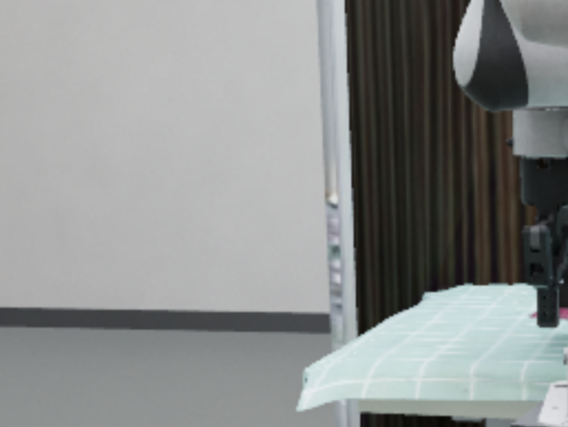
Camera-to-spot at pixel (478, 125) range? Its depth is about 213 cm.
Depth estimate for the spot at pixel (498, 383), please. Depth: 146 cm.
Give the depth of the spot at pixel (425, 142) relative to the camera. Its depth is about 207 cm.
Please estimate how far the spot at pixel (425, 142) lies from the spot at pixel (409, 60). Roughly 11 cm.
